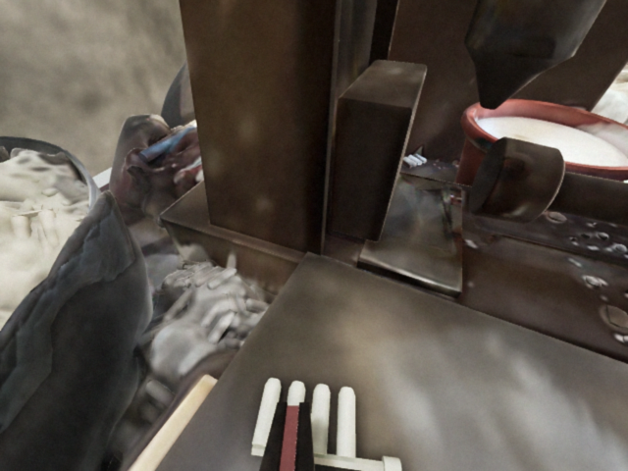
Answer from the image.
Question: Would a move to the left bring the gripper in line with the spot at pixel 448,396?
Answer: no

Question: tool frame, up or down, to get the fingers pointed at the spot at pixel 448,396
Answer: down

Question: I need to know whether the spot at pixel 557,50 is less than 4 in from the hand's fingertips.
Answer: no

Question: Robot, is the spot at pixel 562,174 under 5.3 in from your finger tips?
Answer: no

